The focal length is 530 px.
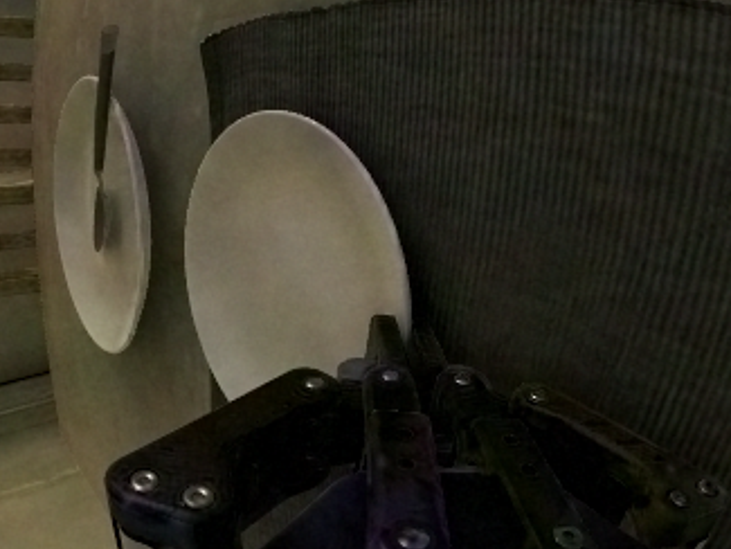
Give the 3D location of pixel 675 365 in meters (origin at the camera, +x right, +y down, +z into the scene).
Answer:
(0.078, 0.021, 0.116)

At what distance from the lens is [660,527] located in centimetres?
8.6

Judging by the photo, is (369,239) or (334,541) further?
(369,239)

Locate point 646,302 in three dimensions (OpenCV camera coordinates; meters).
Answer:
(0.070, 0.006, 0.120)

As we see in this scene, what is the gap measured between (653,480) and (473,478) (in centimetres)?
4.0

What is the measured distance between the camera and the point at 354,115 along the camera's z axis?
17.9 cm

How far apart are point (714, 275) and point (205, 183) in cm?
20.0

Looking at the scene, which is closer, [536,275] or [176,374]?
[536,275]

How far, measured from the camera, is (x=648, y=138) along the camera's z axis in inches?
4.46

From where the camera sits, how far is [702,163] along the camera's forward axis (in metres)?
0.105

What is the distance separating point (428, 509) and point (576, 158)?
95 millimetres

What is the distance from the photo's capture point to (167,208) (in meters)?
0.294

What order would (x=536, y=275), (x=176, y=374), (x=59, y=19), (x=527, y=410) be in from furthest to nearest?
(x=59, y=19) → (x=176, y=374) → (x=536, y=275) → (x=527, y=410)

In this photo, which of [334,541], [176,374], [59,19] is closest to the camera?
[334,541]

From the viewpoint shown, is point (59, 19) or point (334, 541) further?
point (59, 19)

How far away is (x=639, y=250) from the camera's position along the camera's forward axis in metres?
0.120

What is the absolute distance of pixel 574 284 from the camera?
0.438 ft

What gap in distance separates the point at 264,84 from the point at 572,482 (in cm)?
18.3

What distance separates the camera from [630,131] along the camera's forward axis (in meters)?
0.116

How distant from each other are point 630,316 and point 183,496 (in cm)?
11.0

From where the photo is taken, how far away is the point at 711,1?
0.095 metres

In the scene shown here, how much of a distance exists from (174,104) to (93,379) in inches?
12.94

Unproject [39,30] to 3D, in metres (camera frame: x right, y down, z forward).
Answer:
(-0.357, -0.286, 0.477)
